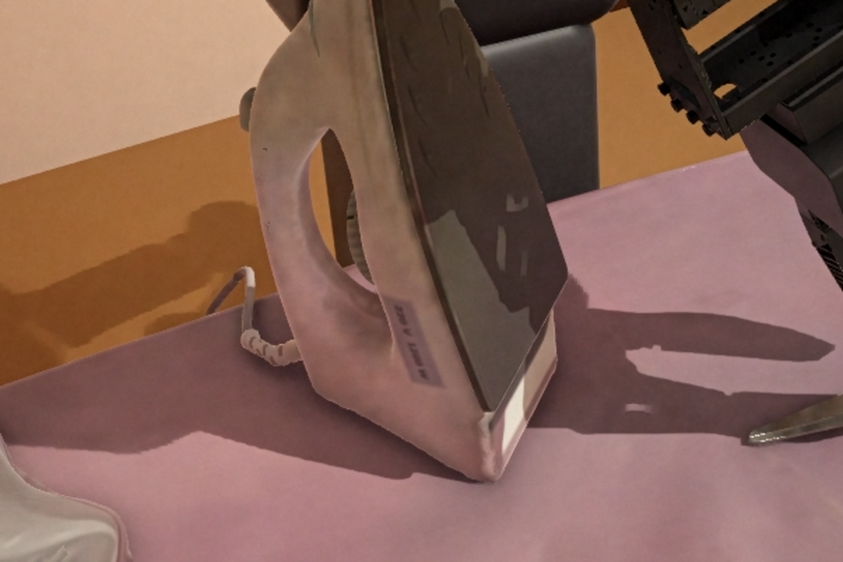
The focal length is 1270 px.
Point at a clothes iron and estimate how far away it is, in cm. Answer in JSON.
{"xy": [411, 51], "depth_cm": 51.9}
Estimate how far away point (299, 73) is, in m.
0.544
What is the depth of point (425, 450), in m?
0.586
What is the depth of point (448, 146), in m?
0.534
